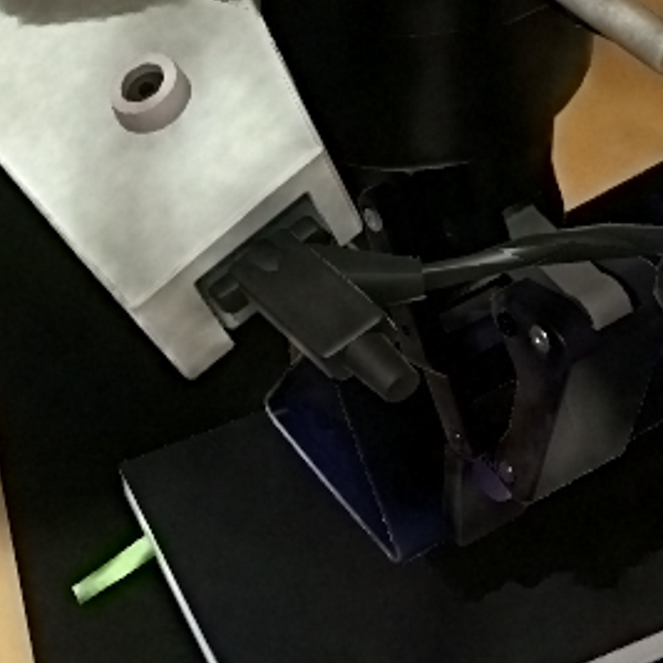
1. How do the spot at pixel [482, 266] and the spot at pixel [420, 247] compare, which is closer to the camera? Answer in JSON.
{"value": "spot at pixel [482, 266]"}
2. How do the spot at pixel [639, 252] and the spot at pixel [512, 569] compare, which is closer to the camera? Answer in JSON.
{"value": "spot at pixel [639, 252]"}
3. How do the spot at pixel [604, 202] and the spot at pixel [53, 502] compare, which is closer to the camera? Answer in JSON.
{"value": "spot at pixel [604, 202]"}
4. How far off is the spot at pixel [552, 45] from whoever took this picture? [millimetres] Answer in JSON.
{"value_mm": 304}
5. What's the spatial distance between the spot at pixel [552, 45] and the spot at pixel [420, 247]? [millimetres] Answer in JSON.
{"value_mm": 58}
